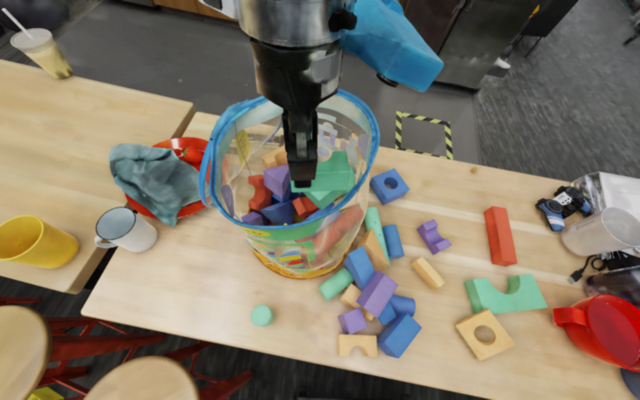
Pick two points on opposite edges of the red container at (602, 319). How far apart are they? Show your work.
Physical size ≈ 12.8 cm
Opposite edges: (596, 295), (596, 358)
Size in pixels = 358 - 295 = 63 px
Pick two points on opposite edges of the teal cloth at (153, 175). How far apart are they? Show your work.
Physical size ≈ 15.1 cm
Opposite edges: (134, 200), (173, 151)
Size in pixels = √((173 - 134)² + (200 - 151)²) = 63 px
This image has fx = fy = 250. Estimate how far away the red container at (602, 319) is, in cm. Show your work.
Depth = focal length × physical size / size in pixels = 250 × 12.8 / 63 = 50.8 cm
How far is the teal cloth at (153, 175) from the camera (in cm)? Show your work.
Depth = focal length × physical size / size in pixels = 250 × 15.1 / 63 = 59.9 cm
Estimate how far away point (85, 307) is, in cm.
52.6
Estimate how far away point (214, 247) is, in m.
0.604
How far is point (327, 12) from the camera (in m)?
0.159
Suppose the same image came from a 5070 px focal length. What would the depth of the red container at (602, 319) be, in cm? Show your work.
Depth = focal length × physical size / size in pixels = 5070 × 12.8 / 63 = 1030.1 cm
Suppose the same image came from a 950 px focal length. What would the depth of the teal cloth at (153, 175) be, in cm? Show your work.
Depth = focal length × physical size / size in pixels = 950 × 15.1 / 63 = 227.7 cm
